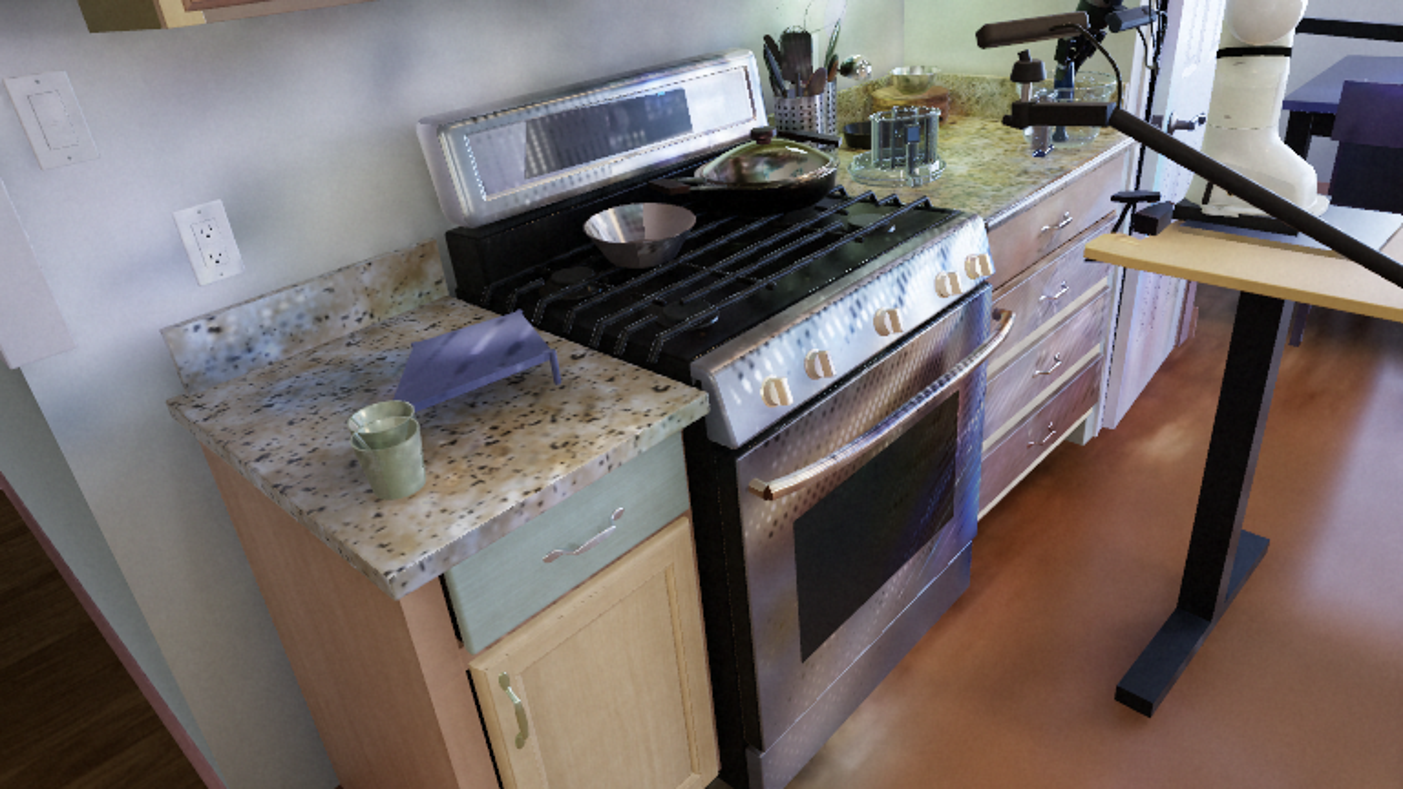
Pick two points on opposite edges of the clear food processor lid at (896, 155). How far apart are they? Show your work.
True size ≈ 16.4 cm
Edges: (896, 105), (896, 188)
Apparent size = 188 − 105 = 83 px
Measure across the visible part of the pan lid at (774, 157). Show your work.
True size ≈ 23.2 cm
Edges: (718, 157), (838, 157)
Apparent size = 838 − 718 = 120 px
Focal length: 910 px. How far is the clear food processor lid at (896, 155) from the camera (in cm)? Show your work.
Distance = focal length × true size ÷ apparent size = 910 × 16.4 ÷ 83 = 179.8 cm
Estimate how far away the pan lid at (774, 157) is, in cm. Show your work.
Distance = focal length × true size ÷ apparent size = 910 × 23.2 ÷ 120 = 175.9 cm
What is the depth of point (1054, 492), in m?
2.412
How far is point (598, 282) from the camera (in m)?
1.521
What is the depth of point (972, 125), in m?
2.323
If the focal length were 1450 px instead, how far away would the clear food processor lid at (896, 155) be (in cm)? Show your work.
Distance = focal length × true size ÷ apparent size = 1450 × 16.4 ÷ 83 = 286.5 cm
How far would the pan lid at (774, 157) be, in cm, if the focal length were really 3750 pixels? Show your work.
Distance = focal length × true size ÷ apparent size = 3750 × 23.2 ÷ 120 = 725.0 cm
